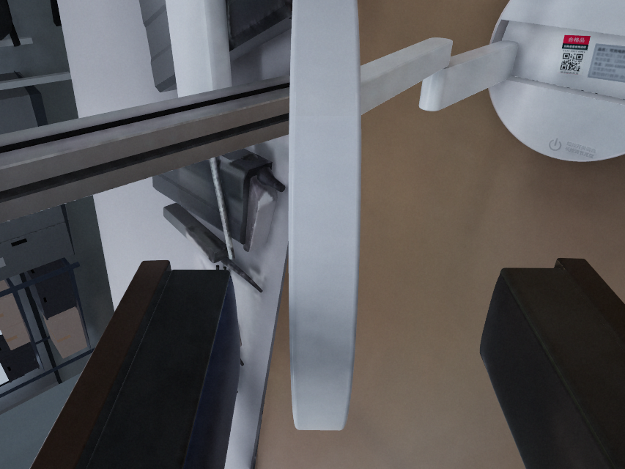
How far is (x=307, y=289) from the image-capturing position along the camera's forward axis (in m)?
0.07

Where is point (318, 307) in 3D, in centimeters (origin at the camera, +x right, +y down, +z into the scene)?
(0.1, 1.2, 7.4)

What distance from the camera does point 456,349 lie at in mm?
471

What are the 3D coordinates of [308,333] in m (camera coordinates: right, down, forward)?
(-0.001, 0.016, 0.076)

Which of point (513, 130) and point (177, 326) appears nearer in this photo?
point (177, 326)

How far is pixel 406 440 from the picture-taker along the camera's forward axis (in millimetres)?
589

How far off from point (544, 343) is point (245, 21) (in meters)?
0.48

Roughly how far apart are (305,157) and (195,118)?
307 mm

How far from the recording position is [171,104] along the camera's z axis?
1.198 feet

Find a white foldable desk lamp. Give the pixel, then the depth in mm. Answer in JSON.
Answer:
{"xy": [585, 87], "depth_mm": 282}

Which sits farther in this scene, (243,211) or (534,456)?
(243,211)

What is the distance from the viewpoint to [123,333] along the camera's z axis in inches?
2.51

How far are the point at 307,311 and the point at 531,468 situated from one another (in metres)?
0.04

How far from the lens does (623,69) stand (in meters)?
0.27

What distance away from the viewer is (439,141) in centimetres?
39.8

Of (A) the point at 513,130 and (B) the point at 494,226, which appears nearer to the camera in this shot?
(A) the point at 513,130

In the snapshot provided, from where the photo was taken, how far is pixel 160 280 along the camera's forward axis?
0.243 feet

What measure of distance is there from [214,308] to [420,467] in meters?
0.61

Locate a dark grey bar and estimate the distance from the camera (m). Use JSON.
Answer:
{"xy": [175, 217], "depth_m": 0.826}

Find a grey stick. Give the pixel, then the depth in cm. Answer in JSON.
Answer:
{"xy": [214, 174], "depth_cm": 61.6}
